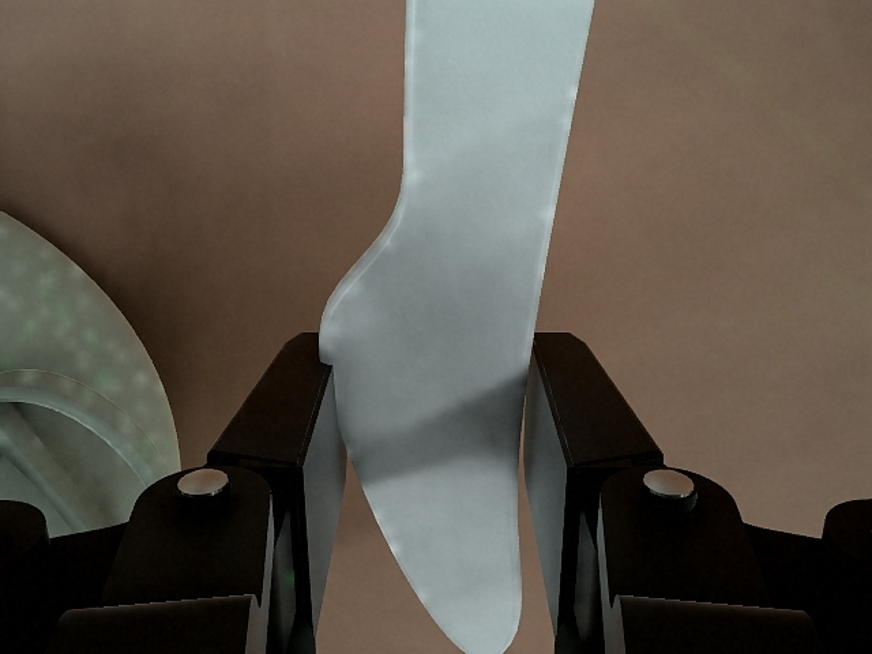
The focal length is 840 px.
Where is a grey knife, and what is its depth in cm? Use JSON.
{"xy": [425, 446], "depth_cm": 11.5}
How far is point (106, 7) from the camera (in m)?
0.292
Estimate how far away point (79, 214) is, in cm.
33.2
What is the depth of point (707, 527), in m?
0.072
